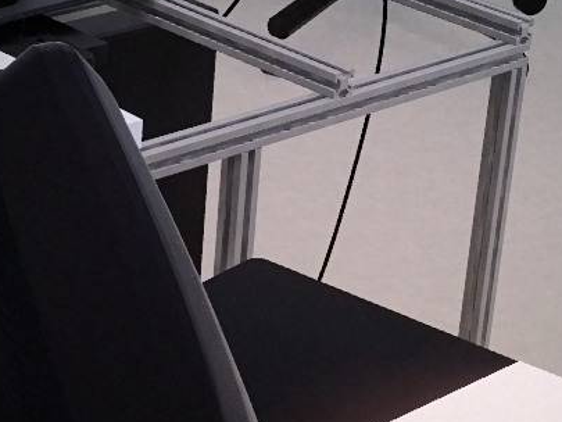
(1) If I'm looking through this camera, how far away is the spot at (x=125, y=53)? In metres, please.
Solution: 1.70
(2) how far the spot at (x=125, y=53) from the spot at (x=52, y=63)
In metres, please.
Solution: 0.65
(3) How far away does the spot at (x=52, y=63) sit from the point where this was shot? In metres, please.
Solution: 1.05
